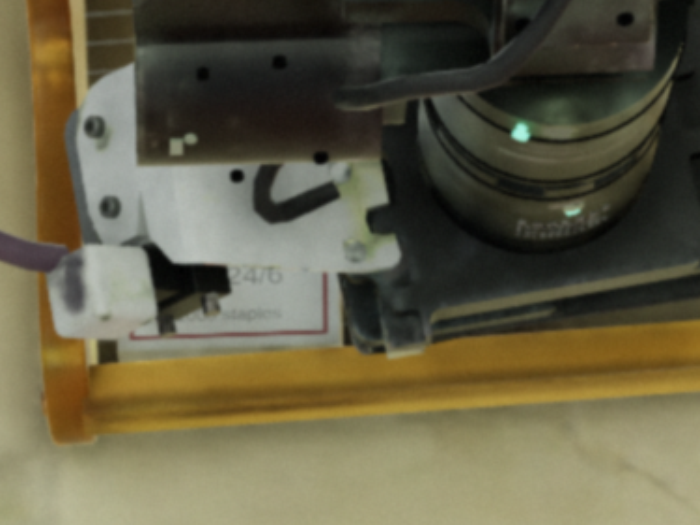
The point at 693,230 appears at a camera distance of 4 ft.
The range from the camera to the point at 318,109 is 4 ft.
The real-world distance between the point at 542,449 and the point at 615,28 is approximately 1 ft.
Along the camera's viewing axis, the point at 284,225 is 4 ft out.
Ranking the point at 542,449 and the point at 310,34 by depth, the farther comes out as the point at 542,449.
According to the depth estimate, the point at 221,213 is 4 ft from the camera.
